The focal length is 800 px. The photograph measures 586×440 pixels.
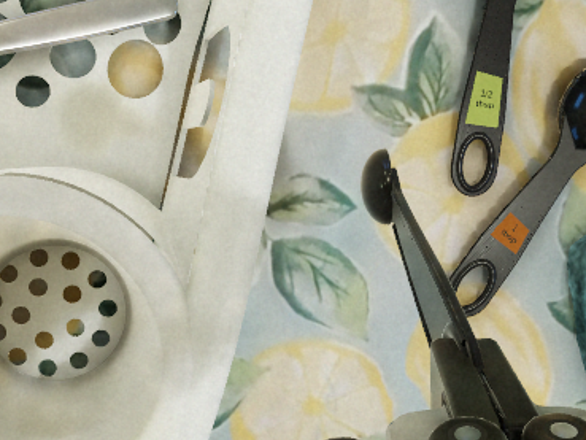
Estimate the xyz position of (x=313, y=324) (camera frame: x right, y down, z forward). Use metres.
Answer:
(0.010, 0.049, 0.374)

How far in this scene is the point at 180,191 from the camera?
309 mm

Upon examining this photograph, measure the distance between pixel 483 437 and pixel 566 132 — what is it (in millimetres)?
280

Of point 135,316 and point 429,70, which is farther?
point 429,70

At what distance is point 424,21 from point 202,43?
4.10 inches

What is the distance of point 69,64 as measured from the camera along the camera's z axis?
352 millimetres

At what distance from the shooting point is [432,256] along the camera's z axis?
0.188m

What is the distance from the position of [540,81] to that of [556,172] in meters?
0.045

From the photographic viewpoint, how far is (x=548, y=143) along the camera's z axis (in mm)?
386

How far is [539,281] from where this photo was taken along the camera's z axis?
38.9cm

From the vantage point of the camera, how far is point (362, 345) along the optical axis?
378 mm

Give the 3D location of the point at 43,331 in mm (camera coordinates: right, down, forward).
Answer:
(-109, 49, 351)

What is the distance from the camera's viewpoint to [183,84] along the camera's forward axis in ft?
1.153

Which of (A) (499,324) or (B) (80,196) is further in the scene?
(A) (499,324)

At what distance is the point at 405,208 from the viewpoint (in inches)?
8.67

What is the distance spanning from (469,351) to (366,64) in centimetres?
23.9

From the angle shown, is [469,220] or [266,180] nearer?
[266,180]
